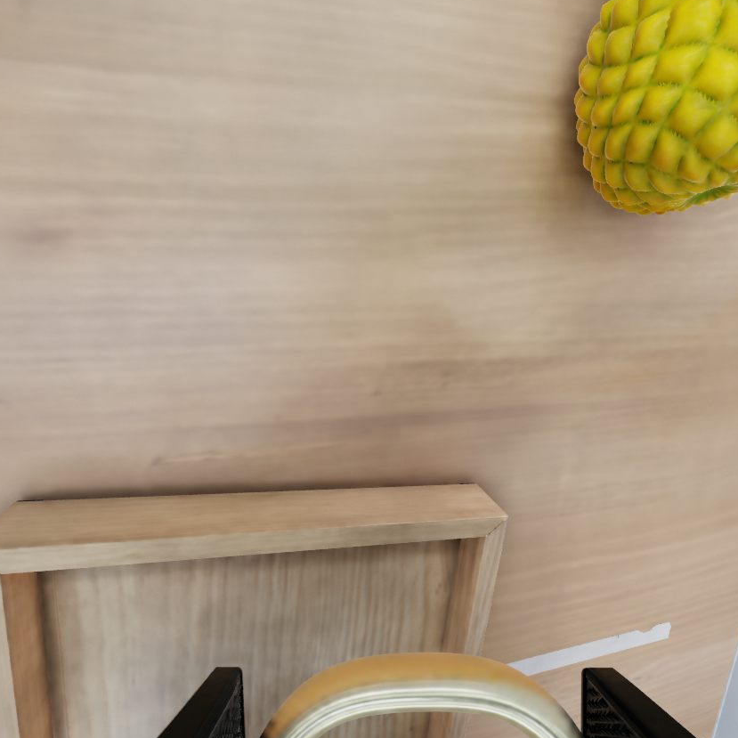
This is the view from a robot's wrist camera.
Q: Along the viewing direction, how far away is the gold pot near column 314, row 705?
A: Approximately 5.8 centimeters.
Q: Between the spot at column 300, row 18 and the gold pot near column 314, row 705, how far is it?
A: Close to 16.0 centimeters.
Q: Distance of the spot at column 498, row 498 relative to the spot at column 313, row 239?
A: That's roughly 12.9 centimeters.
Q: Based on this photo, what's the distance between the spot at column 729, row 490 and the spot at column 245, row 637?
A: approx 24.3 centimeters
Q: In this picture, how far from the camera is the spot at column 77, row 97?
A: Close to 10.6 centimeters.
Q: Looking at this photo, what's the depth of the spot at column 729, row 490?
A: Somewhere near 20.3 centimeters.
